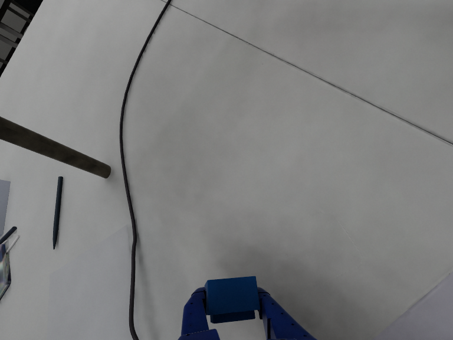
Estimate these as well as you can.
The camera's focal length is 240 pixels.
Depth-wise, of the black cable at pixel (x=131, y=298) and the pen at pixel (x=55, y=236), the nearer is the black cable.
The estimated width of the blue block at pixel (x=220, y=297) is 3.3 cm.
